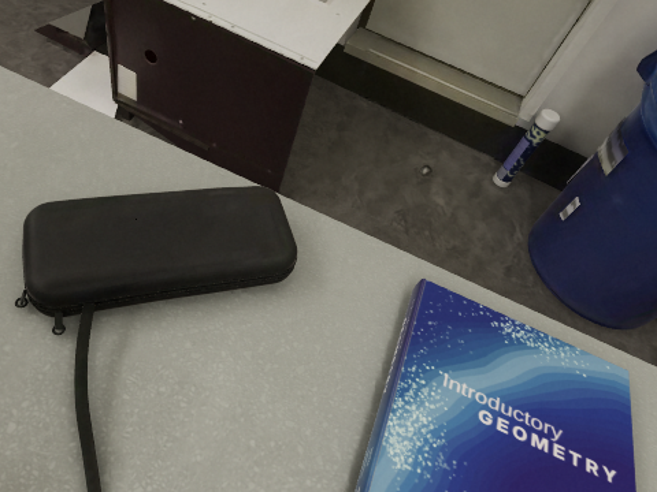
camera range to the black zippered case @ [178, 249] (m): 0.438
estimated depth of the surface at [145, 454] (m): 0.375
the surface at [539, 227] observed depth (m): 1.699
